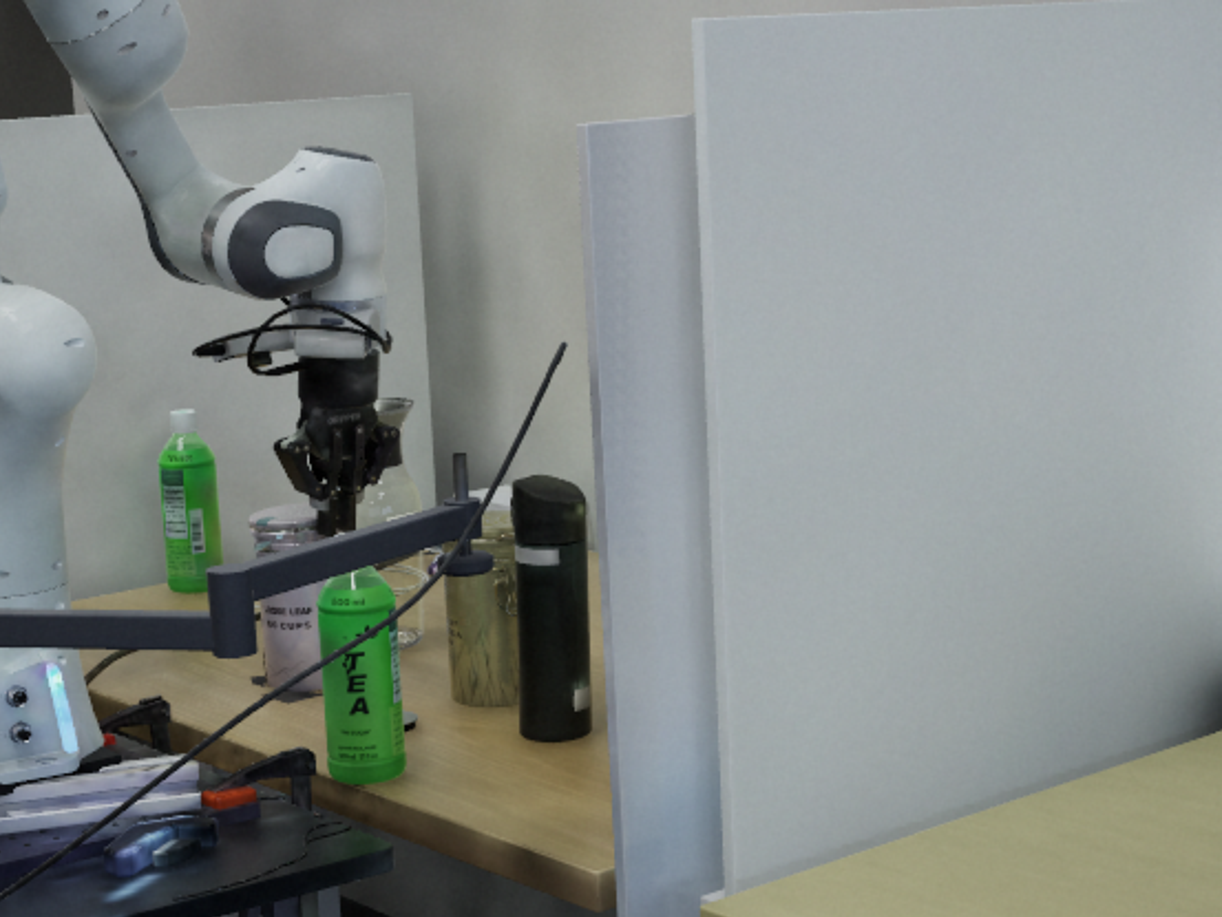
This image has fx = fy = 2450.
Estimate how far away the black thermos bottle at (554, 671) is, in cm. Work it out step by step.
Physical size ≈ 17.6 cm
Opposite edges: (551, 544), (556, 742)
Size in pixels = sqrt((556 - 551)^2 + (742 - 544)^2) = 198 px
Distance from the camera = focal length * physical size / size in pixels = 2450 * 17.6 / 198 = 217.8 cm
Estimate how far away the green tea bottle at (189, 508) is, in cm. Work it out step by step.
Physical size ≈ 18.2 cm
Opposite edges: (184, 433), (196, 591)
Size in pixels = sqrt((196 - 184)^2 + (591 - 433)^2) = 158 px
Distance from the camera = focal length * physical size / size in pixels = 2450 * 18.2 / 158 = 282.2 cm
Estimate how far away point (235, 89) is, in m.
3.603
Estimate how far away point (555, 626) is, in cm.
212.1
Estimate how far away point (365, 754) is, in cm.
203.9
